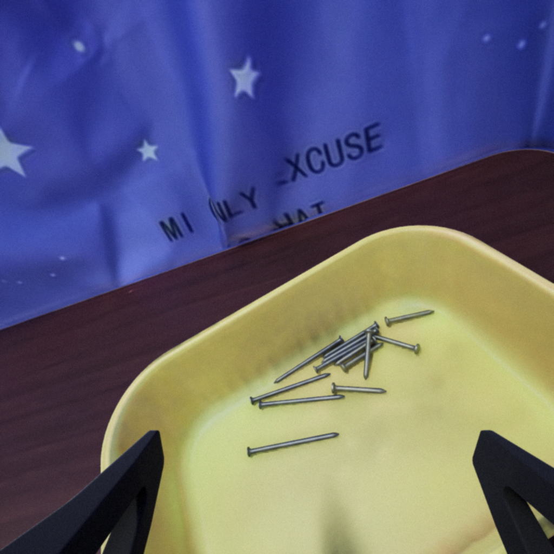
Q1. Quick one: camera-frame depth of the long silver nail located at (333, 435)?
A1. 22.0 centimetres

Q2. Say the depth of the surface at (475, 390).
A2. 21.3 centimetres

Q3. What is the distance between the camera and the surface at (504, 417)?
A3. 19.8 centimetres

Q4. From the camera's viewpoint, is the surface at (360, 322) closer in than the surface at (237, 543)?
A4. no

